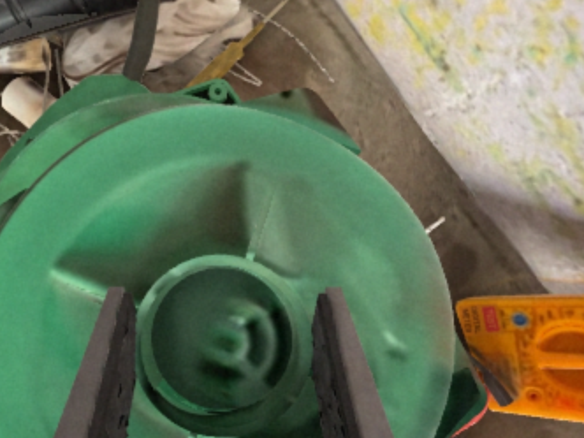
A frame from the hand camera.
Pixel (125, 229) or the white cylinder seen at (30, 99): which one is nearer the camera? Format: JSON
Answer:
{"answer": "pixel (125, 229)"}
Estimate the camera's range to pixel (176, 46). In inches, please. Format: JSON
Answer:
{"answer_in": 12.3}
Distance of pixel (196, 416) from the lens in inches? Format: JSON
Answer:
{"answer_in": 4.8}
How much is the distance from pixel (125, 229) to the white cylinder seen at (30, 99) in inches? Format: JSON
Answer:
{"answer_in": 8.1}
